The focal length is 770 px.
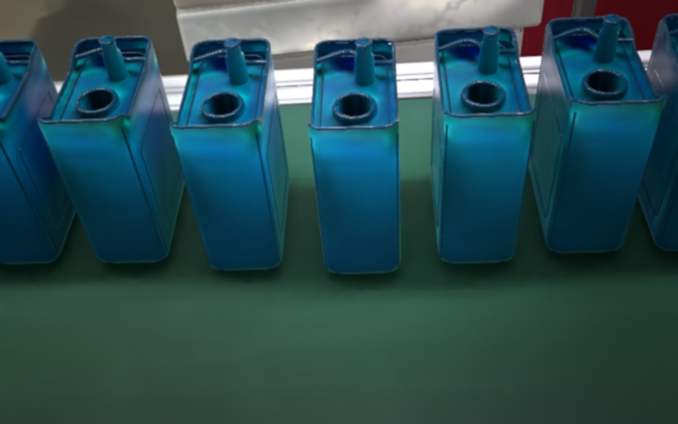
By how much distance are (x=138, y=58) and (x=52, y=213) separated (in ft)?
0.384

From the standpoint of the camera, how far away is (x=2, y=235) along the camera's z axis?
48.6 cm

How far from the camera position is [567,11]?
1479 millimetres

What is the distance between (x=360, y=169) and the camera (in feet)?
1.369

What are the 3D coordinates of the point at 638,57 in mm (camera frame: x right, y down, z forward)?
(171, -88, 440)

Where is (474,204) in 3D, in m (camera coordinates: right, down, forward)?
(0.078, -0.004, 0.444)

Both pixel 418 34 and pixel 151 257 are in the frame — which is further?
pixel 418 34

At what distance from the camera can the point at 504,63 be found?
453 millimetres

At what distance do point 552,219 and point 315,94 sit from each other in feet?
0.532

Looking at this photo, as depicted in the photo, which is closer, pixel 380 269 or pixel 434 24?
pixel 380 269

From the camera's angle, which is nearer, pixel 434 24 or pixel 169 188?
pixel 169 188

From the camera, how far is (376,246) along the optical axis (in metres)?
0.462

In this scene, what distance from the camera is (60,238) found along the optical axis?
0.508 meters

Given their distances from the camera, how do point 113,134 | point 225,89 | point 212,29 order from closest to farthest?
point 113,134 < point 225,89 < point 212,29

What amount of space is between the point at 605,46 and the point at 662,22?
0.154 ft

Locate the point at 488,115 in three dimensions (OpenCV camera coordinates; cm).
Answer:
(7.7, -5.0, 39.7)

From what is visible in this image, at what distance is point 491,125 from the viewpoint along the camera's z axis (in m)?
0.402

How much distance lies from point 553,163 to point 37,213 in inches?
12.45

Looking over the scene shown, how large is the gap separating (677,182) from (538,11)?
0.275 m

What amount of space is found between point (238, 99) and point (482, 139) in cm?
13.9

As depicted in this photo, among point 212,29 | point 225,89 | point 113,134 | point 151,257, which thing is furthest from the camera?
point 212,29

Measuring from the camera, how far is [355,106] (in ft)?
1.444

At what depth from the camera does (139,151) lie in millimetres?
448
